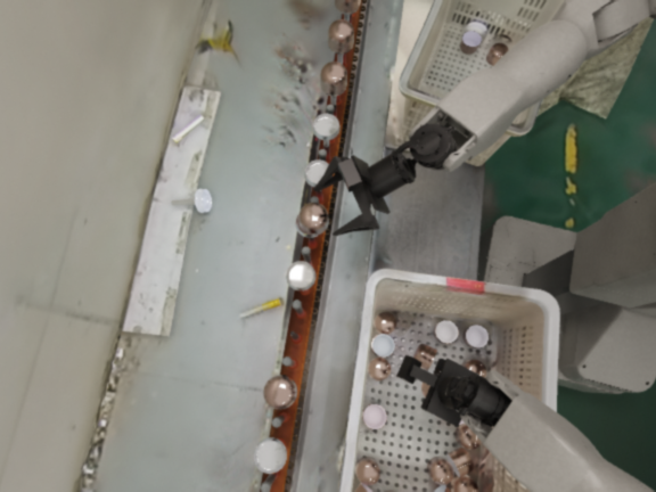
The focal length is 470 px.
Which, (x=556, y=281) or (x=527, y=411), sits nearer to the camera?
(x=527, y=411)

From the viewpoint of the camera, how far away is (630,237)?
3.184 ft

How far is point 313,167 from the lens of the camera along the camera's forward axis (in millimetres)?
909

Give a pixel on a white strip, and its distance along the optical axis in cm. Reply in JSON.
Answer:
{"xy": [142, 311], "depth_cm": 100.6}

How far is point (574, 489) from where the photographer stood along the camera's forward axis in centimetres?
60.8

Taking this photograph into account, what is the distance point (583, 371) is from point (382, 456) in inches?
27.81

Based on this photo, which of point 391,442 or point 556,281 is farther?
point 556,281

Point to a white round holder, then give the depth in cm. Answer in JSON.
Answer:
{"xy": [201, 204], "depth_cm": 102.9}

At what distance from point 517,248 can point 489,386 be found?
99.5 cm

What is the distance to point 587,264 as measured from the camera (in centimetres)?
112.4

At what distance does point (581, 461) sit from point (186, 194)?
898 mm

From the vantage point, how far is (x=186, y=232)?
105.4 cm

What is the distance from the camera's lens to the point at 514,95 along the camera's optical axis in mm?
741

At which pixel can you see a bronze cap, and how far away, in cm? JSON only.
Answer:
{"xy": [308, 222], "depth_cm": 83.5}

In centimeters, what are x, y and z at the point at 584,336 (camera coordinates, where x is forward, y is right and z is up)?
(140.6, 76.2, -26.9)

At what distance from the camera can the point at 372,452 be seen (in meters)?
1.086

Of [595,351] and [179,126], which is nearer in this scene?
[179,126]

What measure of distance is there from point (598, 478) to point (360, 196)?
0.509 meters

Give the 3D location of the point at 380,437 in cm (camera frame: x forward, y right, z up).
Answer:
(109.4, 12.3, -44.6)

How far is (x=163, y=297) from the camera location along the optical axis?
1.014 meters
